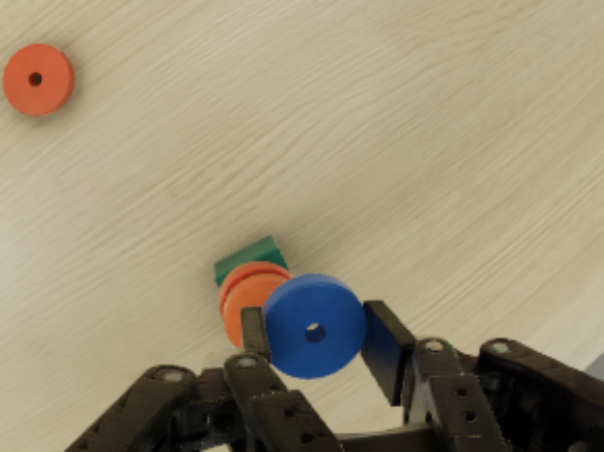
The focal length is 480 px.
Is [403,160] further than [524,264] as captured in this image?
No

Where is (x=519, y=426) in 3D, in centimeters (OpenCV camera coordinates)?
(6.0, 5.2, 11.3)

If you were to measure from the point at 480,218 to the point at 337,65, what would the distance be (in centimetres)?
12.2

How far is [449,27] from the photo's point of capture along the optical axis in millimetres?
244

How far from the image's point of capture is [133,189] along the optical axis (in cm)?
23.3

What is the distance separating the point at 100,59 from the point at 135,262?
0.352 ft

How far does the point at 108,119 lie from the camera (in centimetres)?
22.2

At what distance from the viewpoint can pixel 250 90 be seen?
0.763ft

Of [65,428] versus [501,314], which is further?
[501,314]

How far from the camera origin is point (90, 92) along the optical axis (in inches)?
8.55

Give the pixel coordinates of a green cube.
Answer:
(239, 258)

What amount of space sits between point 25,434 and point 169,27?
0.864ft

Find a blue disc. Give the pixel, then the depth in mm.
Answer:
(326, 353), 165 mm

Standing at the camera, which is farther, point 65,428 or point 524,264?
point 524,264

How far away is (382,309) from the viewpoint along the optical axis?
0.159 m

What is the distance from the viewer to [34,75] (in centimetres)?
20.5

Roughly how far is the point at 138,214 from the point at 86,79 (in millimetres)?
74

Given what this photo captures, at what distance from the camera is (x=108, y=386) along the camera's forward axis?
257 millimetres

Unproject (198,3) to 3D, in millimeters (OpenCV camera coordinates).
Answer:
(-48, -110, 217)
